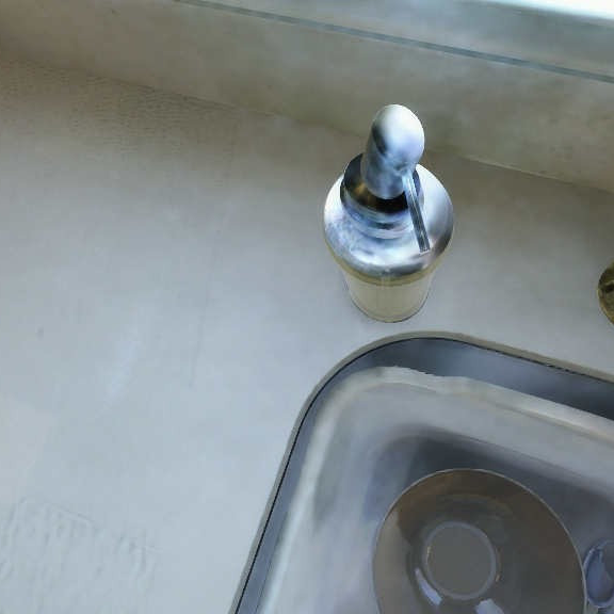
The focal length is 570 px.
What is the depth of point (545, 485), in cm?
54.2
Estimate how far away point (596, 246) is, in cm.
38.5
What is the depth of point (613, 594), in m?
0.506
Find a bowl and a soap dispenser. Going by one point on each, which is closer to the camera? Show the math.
Bowl: at (549, 564), depth ≈ 48.3 cm
Soap dispenser: at (361, 217), depth ≈ 26.2 cm
Comparison: 26.2 < 48.3
Closer to the camera: soap dispenser
